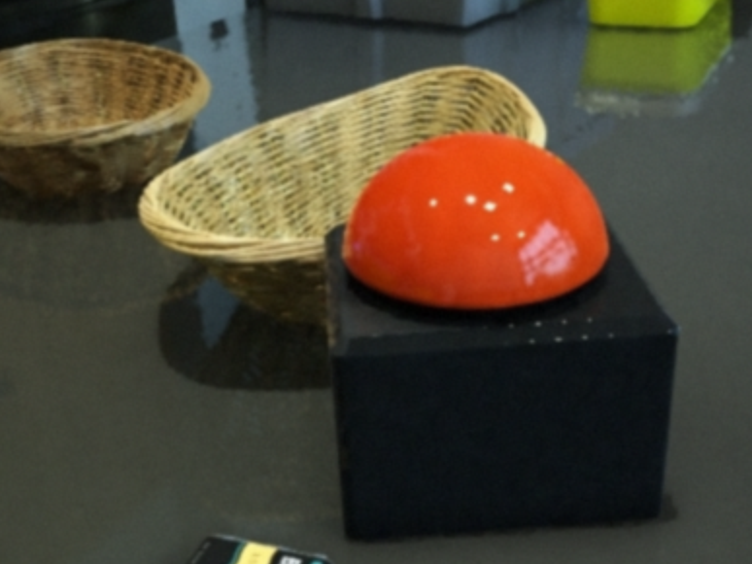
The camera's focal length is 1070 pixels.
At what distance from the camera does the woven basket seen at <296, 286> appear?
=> From the look of it, the woven basket seen at <296, 286> is 440 mm from the camera.
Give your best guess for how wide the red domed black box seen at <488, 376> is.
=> From the image, the width of the red domed black box seen at <488, 376> is estimated at 102 mm.
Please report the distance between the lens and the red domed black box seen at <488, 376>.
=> The range from the camera to the red domed black box seen at <488, 376> is 321 mm.
